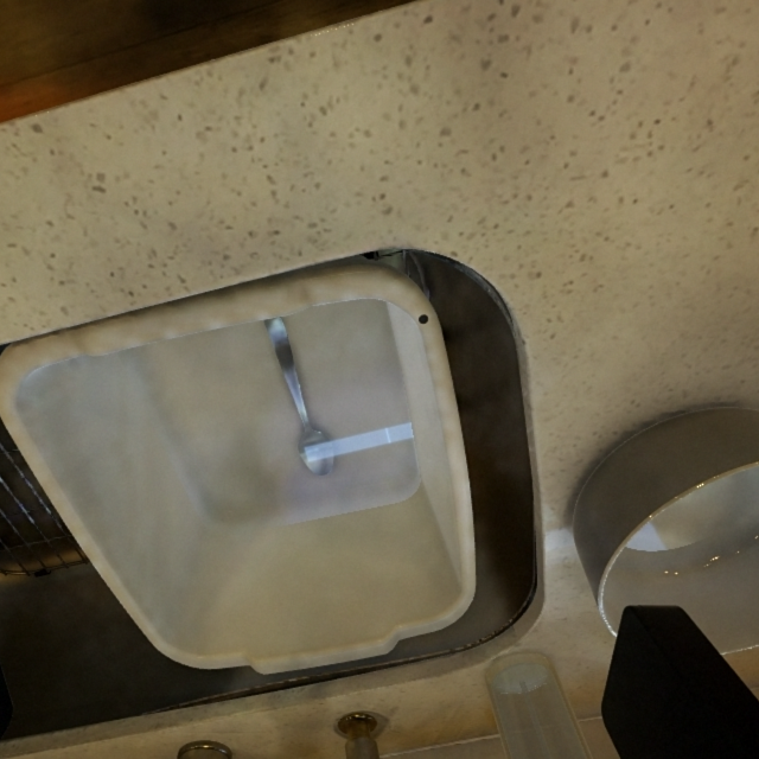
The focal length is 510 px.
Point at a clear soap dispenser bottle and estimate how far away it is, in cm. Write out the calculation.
Location: (521, 706)
Opposite edges: (495, 722), (569, 701)
Size in the image = √((569 - 495)² + (722 - 701)²) = 77 px
Actual size ≈ 6.3 cm
Depth = focal length × actual size / size in the image = 510 × 6.3 / 77 = 41.7 cm
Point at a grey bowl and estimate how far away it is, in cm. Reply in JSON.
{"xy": [676, 520], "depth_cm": 37.8}
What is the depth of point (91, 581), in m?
0.668
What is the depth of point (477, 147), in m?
0.249
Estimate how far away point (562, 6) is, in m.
0.223
